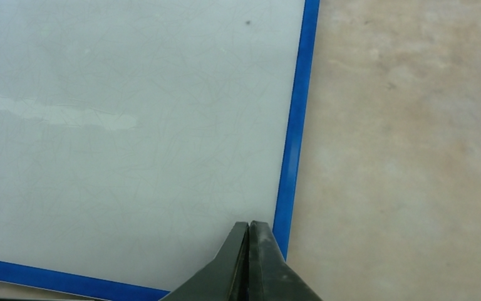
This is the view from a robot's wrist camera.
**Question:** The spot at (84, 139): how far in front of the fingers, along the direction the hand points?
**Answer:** The spot at (84, 139) is 3.4 centimeters ahead.

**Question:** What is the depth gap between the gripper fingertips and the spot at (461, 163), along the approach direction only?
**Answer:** Roughly 3.2 centimeters ahead of the tips.

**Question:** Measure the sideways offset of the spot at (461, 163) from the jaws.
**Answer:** 7.5 centimeters right to line up with the spot at (461, 163).

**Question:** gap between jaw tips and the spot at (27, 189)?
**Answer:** The gap is 8.0 centimeters.

